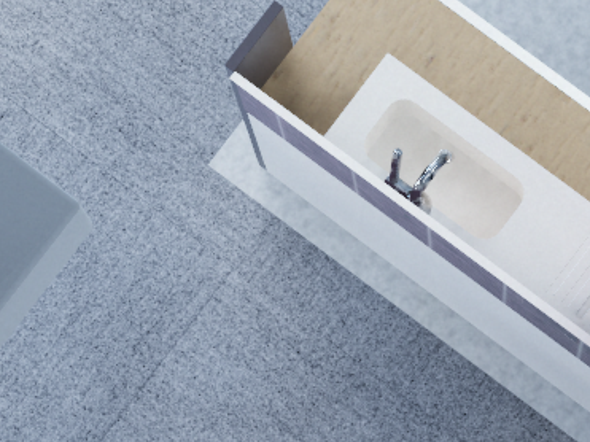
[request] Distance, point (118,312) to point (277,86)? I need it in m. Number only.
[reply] 0.52
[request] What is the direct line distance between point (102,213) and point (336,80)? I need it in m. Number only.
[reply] 0.53
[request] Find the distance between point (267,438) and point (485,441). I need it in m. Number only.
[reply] 0.25
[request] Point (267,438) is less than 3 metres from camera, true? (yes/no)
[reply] No.
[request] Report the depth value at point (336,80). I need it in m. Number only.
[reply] 4.36
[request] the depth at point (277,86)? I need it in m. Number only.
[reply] 4.36
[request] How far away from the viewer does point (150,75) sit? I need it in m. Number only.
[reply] 4.82
